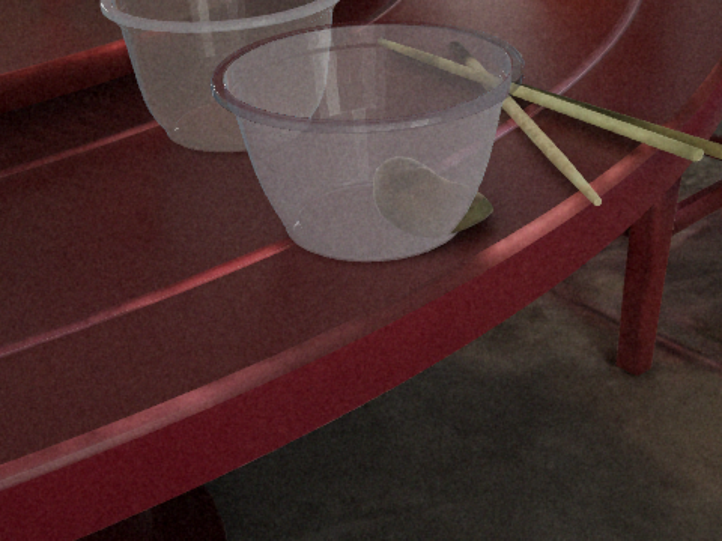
distance from camera to the spot at [60, 529] = 361 mm
depth to the spot at [442, 523] = 1420 mm
front-most of the chopstick at [533, 128], the clear tub at [378, 129] = the clear tub
straight-line distance the chopstick at [533, 128] to the food scrap at [479, 211] = 98 mm
the spot at [127, 107]–the clear tub at [378, 129] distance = 259 mm
